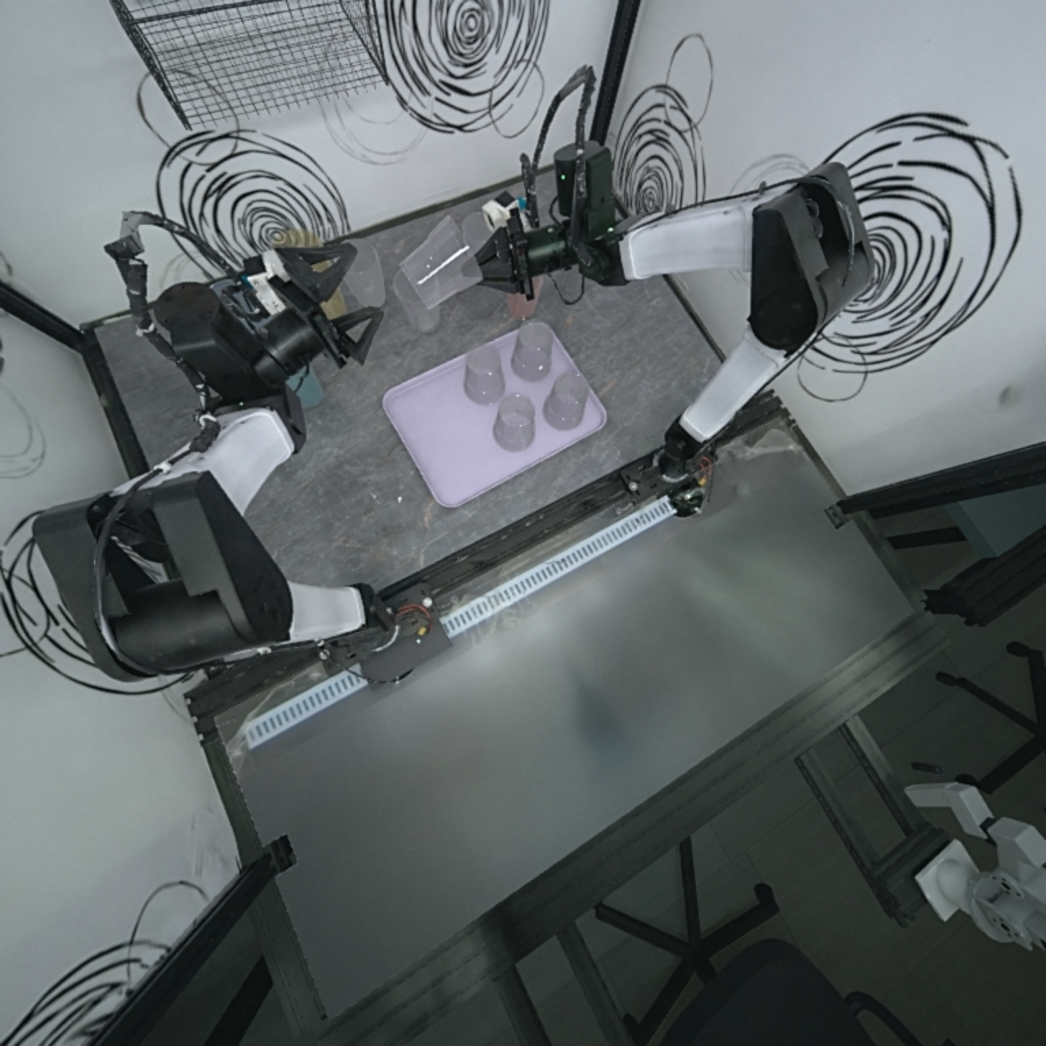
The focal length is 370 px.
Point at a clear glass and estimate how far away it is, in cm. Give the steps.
Location: (518, 417)
Endpoints: (514, 392), (514, 451)
Span in pixels = 451 - 392 = 59 px
Actual span ≈ 11.2 cm
Depth = focal length · actual span / span in pixels = 370 · 11.2 / 59 = 70.2 cm
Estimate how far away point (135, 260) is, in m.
0.28
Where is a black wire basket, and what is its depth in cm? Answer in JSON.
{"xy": [166, 93], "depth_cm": 42.0}
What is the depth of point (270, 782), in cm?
58.5
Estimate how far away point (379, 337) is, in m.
0.76
